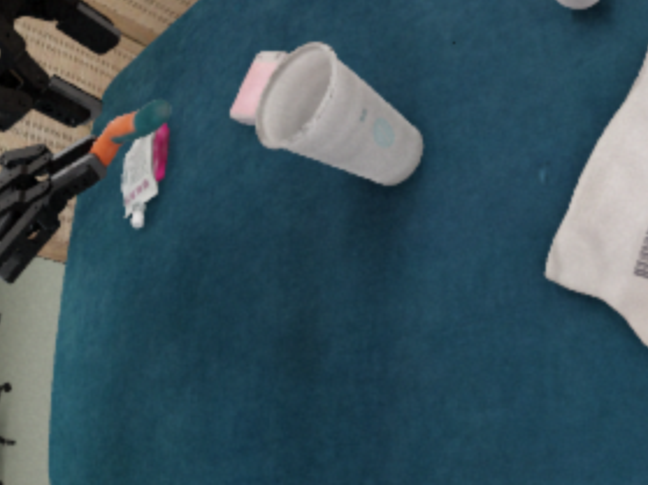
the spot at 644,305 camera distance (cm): 28.5
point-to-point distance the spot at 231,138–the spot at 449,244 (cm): 32.9
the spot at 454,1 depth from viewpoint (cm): 46.9
